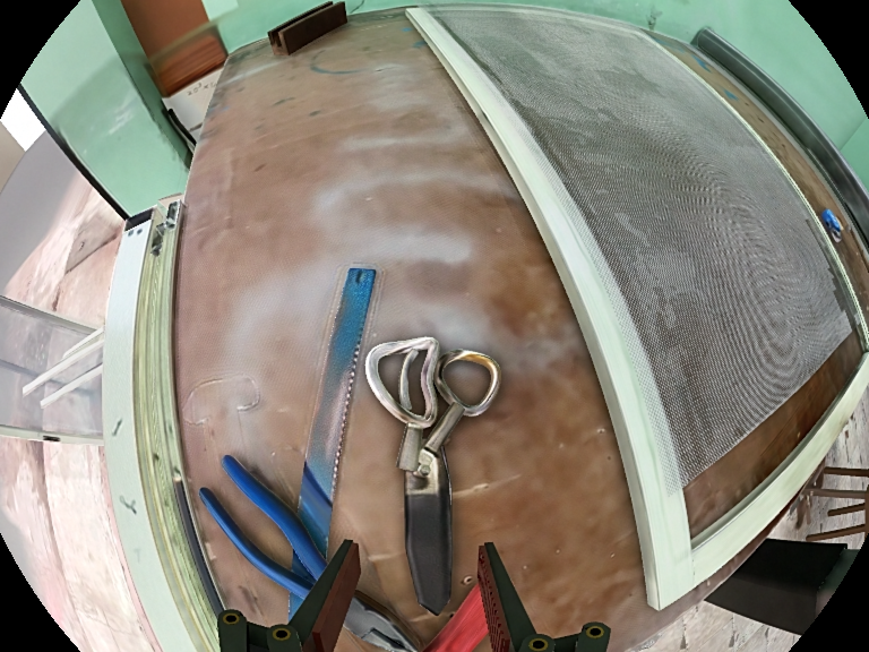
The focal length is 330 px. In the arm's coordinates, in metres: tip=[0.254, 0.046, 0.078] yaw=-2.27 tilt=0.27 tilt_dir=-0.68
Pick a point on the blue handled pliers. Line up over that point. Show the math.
Blue handled pliers: at (285, 514)
Going straight down, the gripper lands at: (423, 531)
Offset right in the image ≈ -0.100 m
Offset up in the image ≈ 0.005 m
Image right, in the arm's axes = (cos(yaw), sin(yaw)) = (cos(-2.27), sin(-2.27)) = (-0.644, -0.765)
Image up, in the arm's axes = (-sin(yaw), cos(yaw)) = (0.765, -0.644)
Move = offset right · image right + offset up · image up = -0.100 · (-0.644, -0.765) + 0.005 · (0.765, -0.644) = (0.068, 0.073) m
New position = tip + move = (0.254, 0.046) + (0.068, 0.073) = (0.322, 0.119) m
Length of the move = √(0.068² + 0.073²) = 0.100 m
Lined up before moving (within 0.02 m)? 0.100 ≥ 0.02, so no
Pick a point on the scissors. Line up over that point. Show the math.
Scissors: at (428, 485)
Going straight down, the gripper lands at: (423, 531)
Offset right in the image ≈ 0.004 m
Offset up in the image ≈ 0.036 m
Image right, in the arm's axes = (cos(yaw), sin(yaw)) = (cos(-2.27), sin(-2.27)) = (-0.644, -0.765)
Image up, in the arm's axes = (-sin(yaw), cos(yaw)) = (0.765, -0.644)
Move = offset right · image right + offset up · image up = 0.004 · (-0.644, -0.765) + 0.036 · (0.765, -0.644) = (0.025, -0.026) m
New position = tip + move = (0.254, 0.046) + (0.025, -0.026) = (0.279, 0.020) m
Length of the move = √(0.025² + (-0.026)²) = 0.036 m
Lined up before moving (within 0.02 m)? 0.036 ≥ 0.02, so no
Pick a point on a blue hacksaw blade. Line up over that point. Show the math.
Blue hacksaw blade: at (329, 419)
Going straight down, the gripper lands at: (423, 531)
Offset right in the image ≈ -0.072 m
Offset up in the image ≈ 0.081 m
Image right, in the arm's axes = (cos(yaw), sin(yaw)) = (cos(-2.27), sin(-2.27)) = (-0.644, -0.765)
Image up, in the arm's axes = (-sin(yaw), cos(yaw)) = (0.765, -0.644)
Move = offset right · image right + offset up · image up = -0.072 · (-0.644, -0.765) + 0.081 · (0.765, -0.644) = (0.108, 0.003) m
New position = tip + move = (0.254, 0.046) + (0.108, 0.003) = (0.362, 0.049) m
Length of the move = √(0.108² + 0.003²) = 0.108 m
Lined up before moving (within 0.02 m)? 0.108 ≥ 0.02, so no
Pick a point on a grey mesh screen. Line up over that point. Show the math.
Grey mesh screen: at (629, 180)
Going straight down, the gripper lands at: (423, 531)
Offset right in the image ≈ 0.239 m
Offset up in the image ≈ 0.340 m
Image right, in the arm's axes = (cos(yaw), sin(yaw)) = (cos(-2.27), sin(-2.27)) = (-0.644, -0.765)
Image up, in the arm's axes = (-sin(yaw), cos(yaw)) = (0.765, -0.644)
Move = offset right · image right + offset up · image up = 0.239 · (-0.644, -0.765) + 0.340 · (0.765, -0.644) = (0.106, -0.402) m
New position = tip + move = (0.254, 0.046) + (0.106, -0.402) = (0.360, -0.356) m
Length of the move = √(0.106² + (-0.402)²) = 0.416 m
Lined up before moving (within 0.02 m)? 0.416 ≥ 0.02, so no
